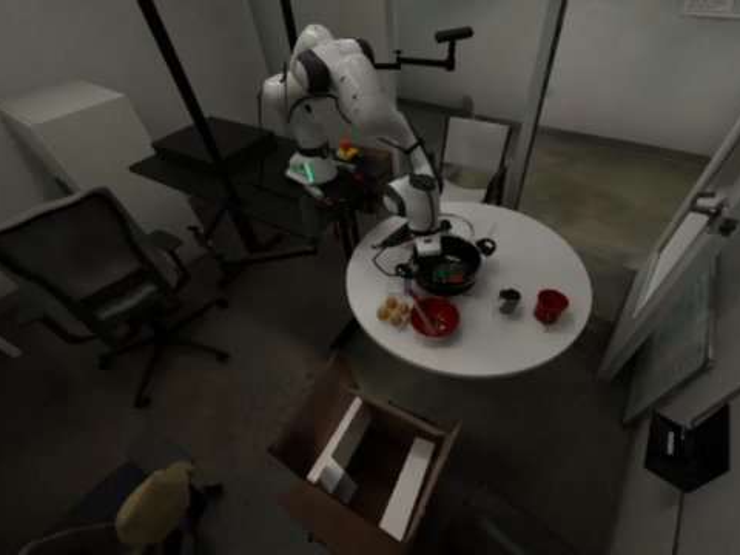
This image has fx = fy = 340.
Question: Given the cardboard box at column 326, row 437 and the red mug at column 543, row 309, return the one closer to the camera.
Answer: the cardboard box

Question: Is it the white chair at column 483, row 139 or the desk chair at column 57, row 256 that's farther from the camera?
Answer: the white chair

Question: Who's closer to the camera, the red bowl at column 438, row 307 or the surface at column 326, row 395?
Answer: the surface at column 326, row 395

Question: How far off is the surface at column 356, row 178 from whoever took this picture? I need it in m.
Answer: 1.43 m

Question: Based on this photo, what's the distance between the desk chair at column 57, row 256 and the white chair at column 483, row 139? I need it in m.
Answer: 2.24 m

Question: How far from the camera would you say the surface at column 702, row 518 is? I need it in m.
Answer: 0.74 m

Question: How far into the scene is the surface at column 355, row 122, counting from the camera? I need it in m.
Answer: 0.87 m

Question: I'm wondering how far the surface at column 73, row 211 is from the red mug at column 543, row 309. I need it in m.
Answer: 1.67 m

